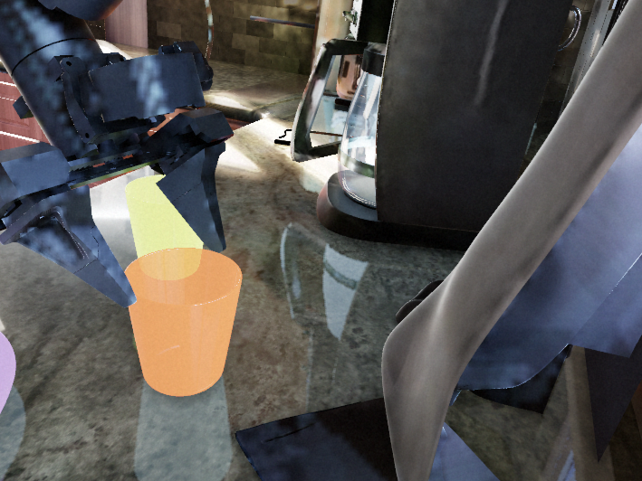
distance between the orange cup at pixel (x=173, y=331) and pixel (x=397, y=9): 15.0 inches.
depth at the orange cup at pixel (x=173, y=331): 12.7 inches.
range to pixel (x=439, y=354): 9.0 inches.
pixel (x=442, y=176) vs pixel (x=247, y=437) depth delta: 10.0 inches.
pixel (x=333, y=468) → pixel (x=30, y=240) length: 8.9 inches.
